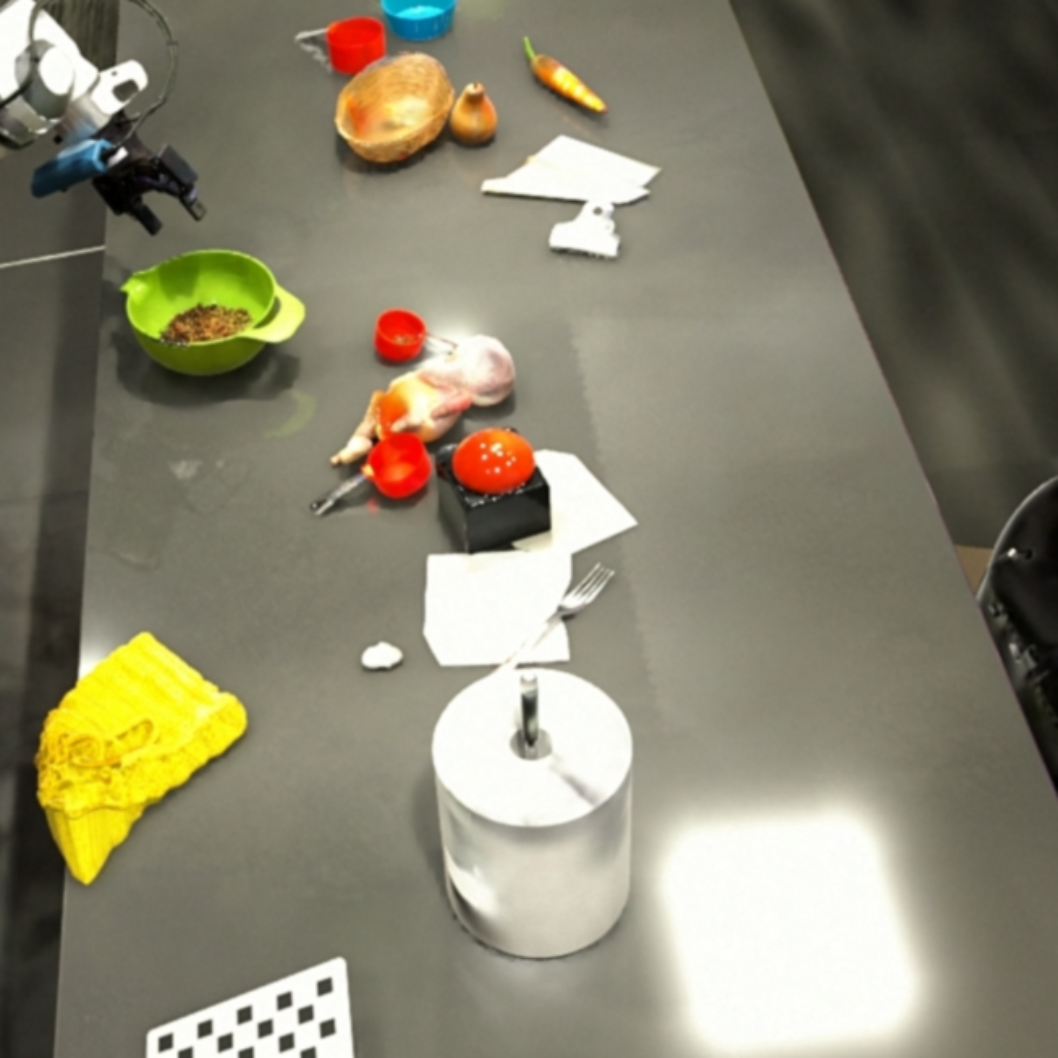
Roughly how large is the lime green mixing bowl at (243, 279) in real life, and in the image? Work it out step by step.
Physical span: about 19.0 cm
Edge pixels: (137, 340), (276, 283)
Apparent span = sqrt((276 - 137)^2 + (340 - 283)^2) = 150 px
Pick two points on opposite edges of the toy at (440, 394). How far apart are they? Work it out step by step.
Physical span: about 23.8 cm
Edge pixels: (339, 452), (511, 355)
Apparent span = sqrt((511 - 339)^2 + (452 - 355)^2) = 197 px
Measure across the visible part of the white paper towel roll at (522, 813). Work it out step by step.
Physical span: about 16.6 cm
Edge pixels: (438, 813), (630, 813)
Apparent span = 630 - 438 = 192 px
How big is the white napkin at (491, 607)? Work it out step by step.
Physical span: about 14.1 cm
Edge pixels: (425, 607), (556, 607)
Apparent span = 556 - 425 = 131 px
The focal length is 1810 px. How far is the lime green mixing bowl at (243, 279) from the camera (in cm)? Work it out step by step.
Depth = focal length * physical span / apparent span = 1810 * 19.0 / 150 = 229.3 cm
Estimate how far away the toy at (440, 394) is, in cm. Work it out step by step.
Depth = focal length * physical span / apparent span = 1810 * 23.8 / 197 = 218.7 cm
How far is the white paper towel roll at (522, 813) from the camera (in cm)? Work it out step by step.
Depth = focal length * physical span / apparent span = 1810 * 16.6 / 192 = 156.5 cm
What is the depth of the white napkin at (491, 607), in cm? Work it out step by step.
Depth = focal length * physical span / apparent span = 1810 * 14.1 / 131 = 194.8 cm
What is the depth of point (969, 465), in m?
3.311
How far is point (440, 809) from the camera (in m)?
1.588
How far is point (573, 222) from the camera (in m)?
2.391
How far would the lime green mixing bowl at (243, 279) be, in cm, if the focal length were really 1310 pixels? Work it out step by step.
Depth = focal length * physical span / apparent span = 1310 * 19.0 / 150 = 165.9 cm
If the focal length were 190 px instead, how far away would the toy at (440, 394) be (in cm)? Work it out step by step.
Depth = focal length * physical span / apparent span = 190 * 23.8 / 197 = 23.0 cm
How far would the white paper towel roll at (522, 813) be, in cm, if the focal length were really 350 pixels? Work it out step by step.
Depth = focal length * physical span / apparent span = 350 * 16.6 / 192 = 30.3 cm
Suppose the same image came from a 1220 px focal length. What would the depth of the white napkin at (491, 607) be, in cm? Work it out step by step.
Depth = focal length * physical span / apparent span = 1220 * 14.1 / 131 = 131.3 cm
